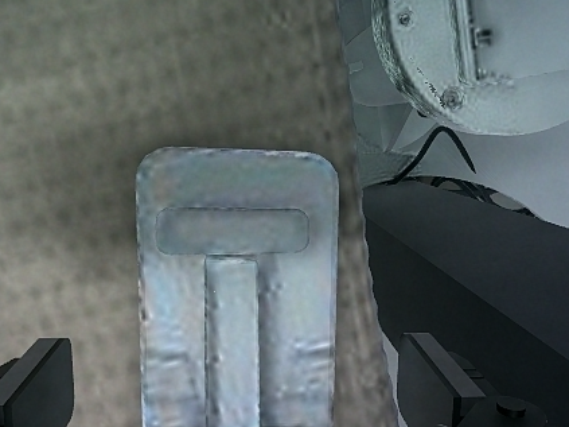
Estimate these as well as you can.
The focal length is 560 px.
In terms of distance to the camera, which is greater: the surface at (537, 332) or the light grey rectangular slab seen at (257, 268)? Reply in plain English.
The surface at (537, 332) is further away.
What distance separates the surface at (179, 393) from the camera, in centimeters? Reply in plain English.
The depth is 18.9 cm.
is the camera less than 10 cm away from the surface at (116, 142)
nope
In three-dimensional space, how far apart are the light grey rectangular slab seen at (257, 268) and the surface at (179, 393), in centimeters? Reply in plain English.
Best guess: 5.3 cm.
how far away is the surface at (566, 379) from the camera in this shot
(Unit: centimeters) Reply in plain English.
27.1 cm from the camera.
